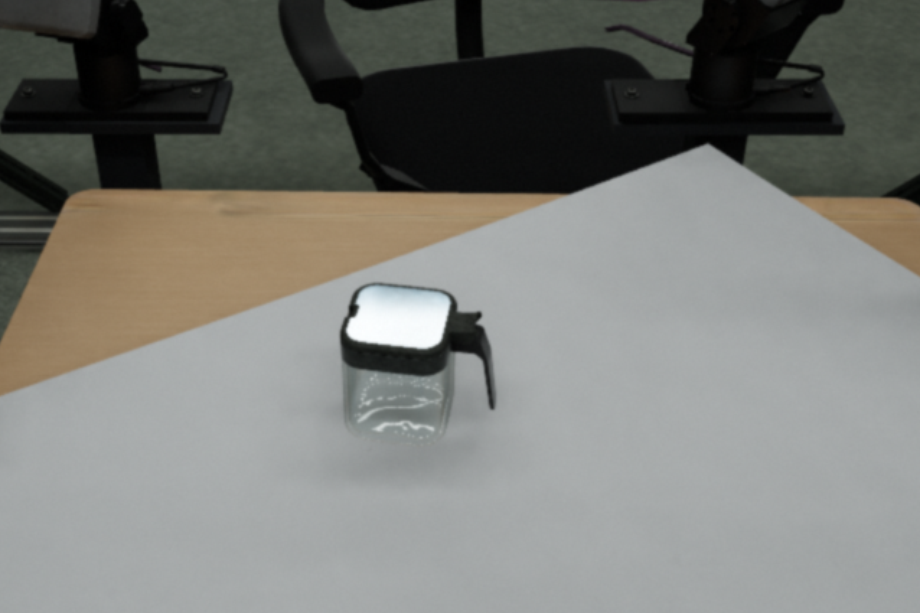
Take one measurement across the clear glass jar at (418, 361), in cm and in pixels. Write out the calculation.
Physical span ≈ 11.2 cm
Edge pixels: (418, 287), (418, 445)
Span in the image = 445 − 287 = 158 px
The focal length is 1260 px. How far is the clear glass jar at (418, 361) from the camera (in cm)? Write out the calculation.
Distance from the camera = focal length × physical span ÷ span in the image = 1260 × 11.2 ÷ 158 = 89.3 cm
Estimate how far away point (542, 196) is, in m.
1.196
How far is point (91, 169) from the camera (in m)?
2.504
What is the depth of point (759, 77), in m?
1.605
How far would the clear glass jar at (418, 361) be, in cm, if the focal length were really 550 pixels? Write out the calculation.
Distance from the camera = focal length × physical span ÷ span in the image = 550 × 11.2 ÷ 158 = 39.0 cm
